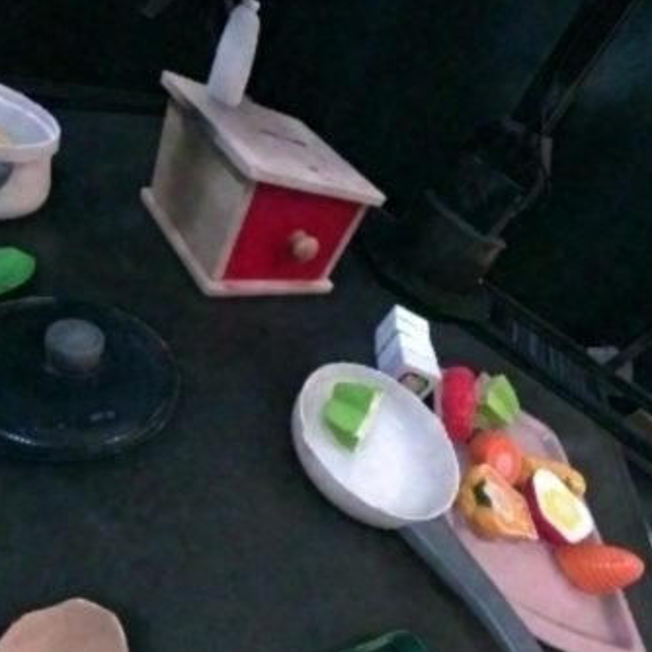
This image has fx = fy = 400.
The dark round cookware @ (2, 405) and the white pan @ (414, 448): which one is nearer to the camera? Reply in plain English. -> For the dark round cookware @ (2, 405) versus the white pan @ (414, 448), closer to the camera is the dark round cookware.
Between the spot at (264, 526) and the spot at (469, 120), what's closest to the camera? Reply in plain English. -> Measured from the camera, the closer of the spot at (264, 526) and the spot at (469, 120) is the spot at (264, 526).
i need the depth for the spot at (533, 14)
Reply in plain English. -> The depth of the spot at (533, 14) is 62.0 cm.
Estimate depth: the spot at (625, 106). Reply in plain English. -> The image puts the spot at (625, 106) at a depth of 59.3 cm.
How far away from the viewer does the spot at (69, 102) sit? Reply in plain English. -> The depth of the spot at (69, 102) is 46.1 cm.
